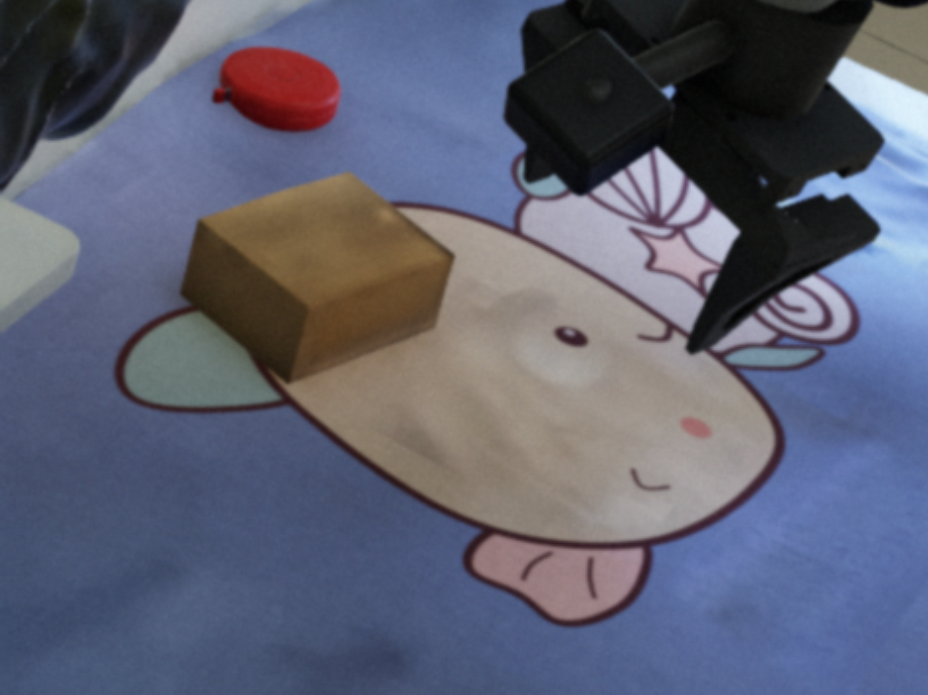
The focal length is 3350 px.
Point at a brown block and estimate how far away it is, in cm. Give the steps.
Pixel: (285, 301)
Opposite edges: (206, 314), (430, 235)
Span in pixels = √((430 − 206)² + (314 − 235)²) = 238 px
Physical span ≈ 9.5 cm
Depth = focal length × physical span / span in pixels = 3350 × 9.5 / 238 = 133.7 cm
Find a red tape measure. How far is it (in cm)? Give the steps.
Pixel: (264, 72)
Opposite edges: (219, 72), (337, 106)
Span in pixels = √((337 − 219)² + (106 − 72)²) = 123 px
Physical span ≈ 5.2 cm
Depth = focal length × physical span / span in pixels = 3350 × 5.2 / 123 = 141.6 cm
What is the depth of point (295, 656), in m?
1.128
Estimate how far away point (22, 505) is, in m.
1.150
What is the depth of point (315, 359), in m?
1.266
